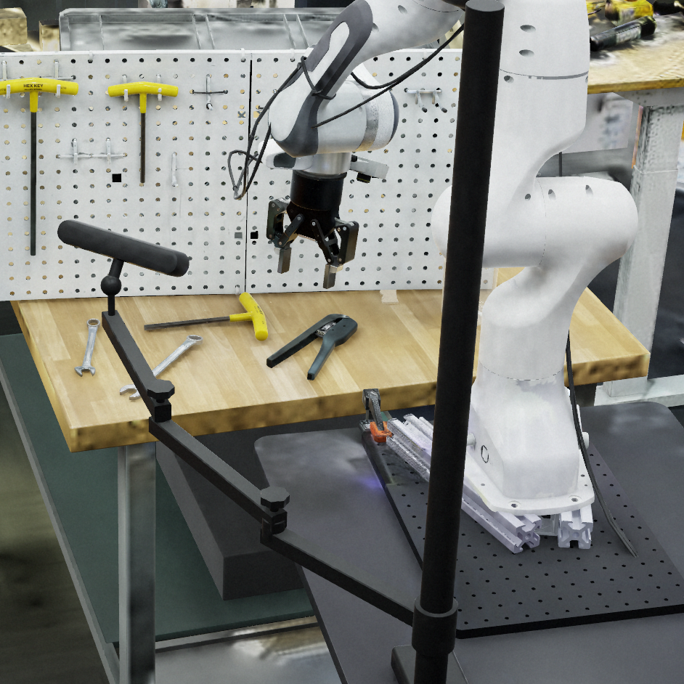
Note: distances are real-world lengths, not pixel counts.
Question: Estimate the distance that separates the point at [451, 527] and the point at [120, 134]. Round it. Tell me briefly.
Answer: approx 4 feet

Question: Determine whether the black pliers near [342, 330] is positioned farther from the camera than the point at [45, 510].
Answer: No.

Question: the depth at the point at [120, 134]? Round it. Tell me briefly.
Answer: Depth: 10 feet.

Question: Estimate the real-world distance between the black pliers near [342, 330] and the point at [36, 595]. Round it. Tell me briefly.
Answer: Around 3 feet, point to point.

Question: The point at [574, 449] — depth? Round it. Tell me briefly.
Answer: 8 feet or so.

